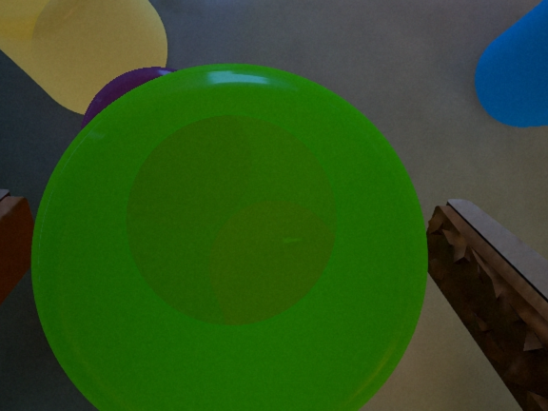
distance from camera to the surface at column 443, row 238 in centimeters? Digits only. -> 6.4
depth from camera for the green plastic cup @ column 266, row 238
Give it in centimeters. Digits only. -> 5.0
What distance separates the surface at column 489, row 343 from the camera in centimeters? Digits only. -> 5.3
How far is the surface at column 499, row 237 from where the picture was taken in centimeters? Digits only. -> 5.9
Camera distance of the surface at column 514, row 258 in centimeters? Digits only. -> 5.4
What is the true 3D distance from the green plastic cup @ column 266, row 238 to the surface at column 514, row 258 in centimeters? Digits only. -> 3.5
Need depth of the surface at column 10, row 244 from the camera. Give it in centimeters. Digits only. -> 5.7
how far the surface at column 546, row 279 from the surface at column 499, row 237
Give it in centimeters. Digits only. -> 1.0
